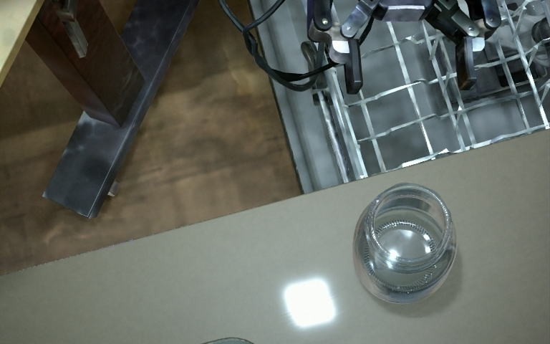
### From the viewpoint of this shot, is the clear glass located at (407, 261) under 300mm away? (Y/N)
N

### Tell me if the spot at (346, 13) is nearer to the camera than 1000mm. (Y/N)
N

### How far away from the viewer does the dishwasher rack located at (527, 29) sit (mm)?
Approximately 1387mm

